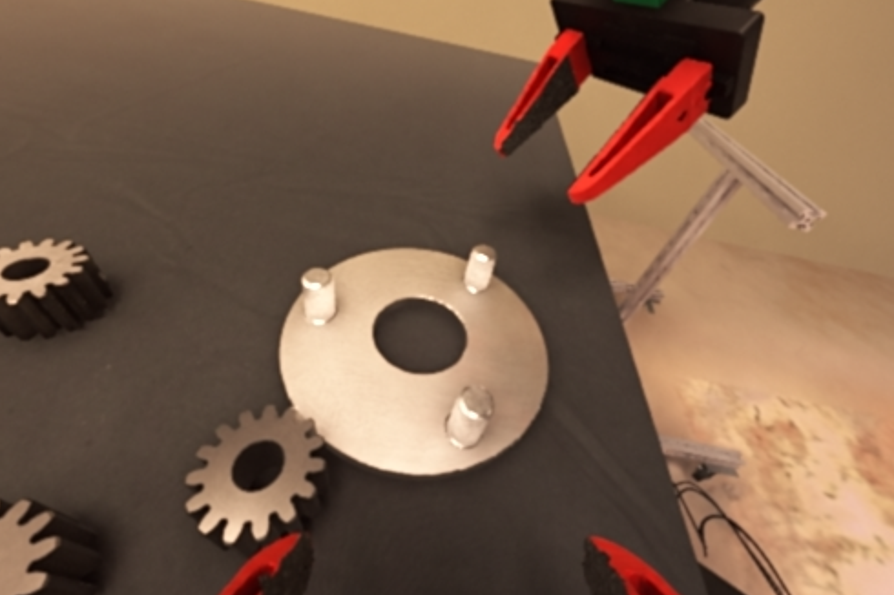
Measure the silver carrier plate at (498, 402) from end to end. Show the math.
Physical size: about 13.1 cm
Edge pixels: (281, 369), (547, 358)
Size in pixels = sqrt((547 - 281)^2 + (369 - 358)^2) = 266 px
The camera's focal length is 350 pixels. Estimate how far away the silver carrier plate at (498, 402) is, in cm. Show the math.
Distance from the camera = focal length * physical size / size in pixels = 350 * 13.1 / 266 = 17.2 cm
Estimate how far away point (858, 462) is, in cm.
124.0
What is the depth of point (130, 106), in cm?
33.4
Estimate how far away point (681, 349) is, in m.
1.501
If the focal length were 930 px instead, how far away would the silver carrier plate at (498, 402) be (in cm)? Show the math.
Distance from the camera = focal length * physical size / size in pixels = 930 * 13.1 / 266 = 45.8 cm
